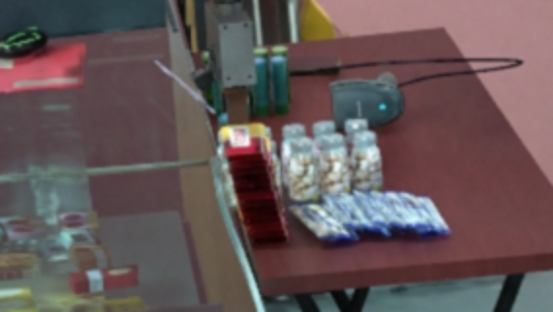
Input: distance from the candy jar @ (308, 172) to the grey barcode scanner @ (372, 98)? Answer in m. Leave out the unit.
Output: 0.36
Input: How far does the candy jar @ (308, 172) lie from the point of view of this shot? Answer in m. Leave out the unit.
Output: 4.57
Input: How far is the black computer mouse @ (16, 49) from where the picture was taken? Answer in m. Leave out the unit.
Output: 5.05
Input: Estimate depth: the grey barcode scanner @ (372, 98). Answer in m. Leave out the unit.
Output: 4.91
Input: Quick one: depth of the point at (439, 238)? Answer in m. Leave out the unit.
Output: 4.40
